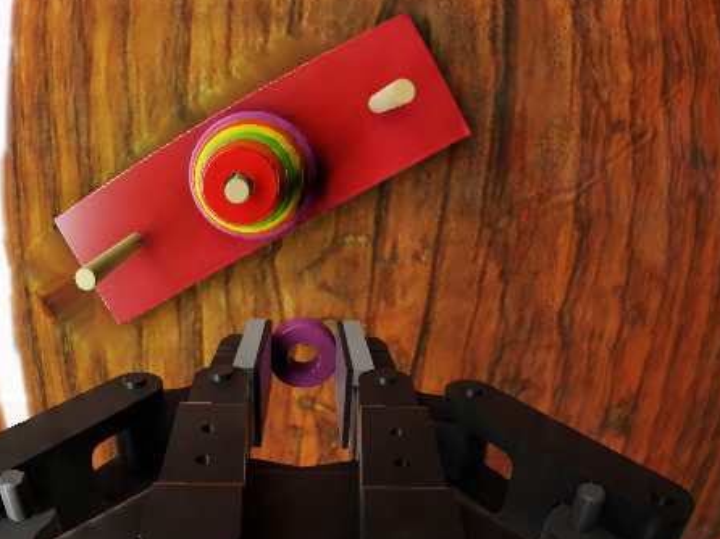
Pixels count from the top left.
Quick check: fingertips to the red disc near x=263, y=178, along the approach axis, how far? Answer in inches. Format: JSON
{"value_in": 1.1}
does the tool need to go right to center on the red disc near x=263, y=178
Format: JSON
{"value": false}
